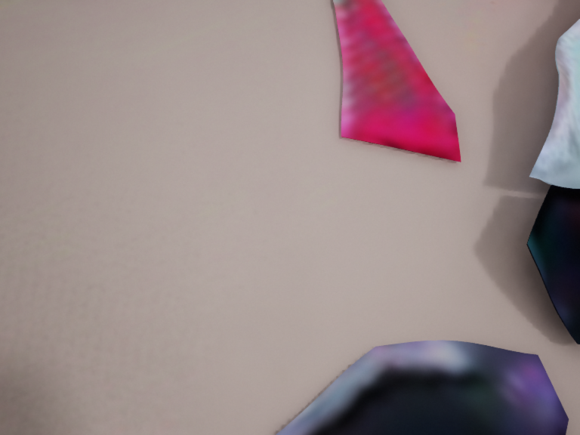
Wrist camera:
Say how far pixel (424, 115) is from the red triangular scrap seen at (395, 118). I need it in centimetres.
Looks like 1.2 centimetres.
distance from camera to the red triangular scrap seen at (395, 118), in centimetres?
That's 28.2 centimetres.
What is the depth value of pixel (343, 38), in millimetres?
Around 301 millimetres.
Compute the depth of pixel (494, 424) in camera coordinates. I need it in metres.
It's about 0.227 metres away.
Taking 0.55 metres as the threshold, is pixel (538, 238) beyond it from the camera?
No.
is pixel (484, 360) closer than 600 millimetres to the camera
Yes.
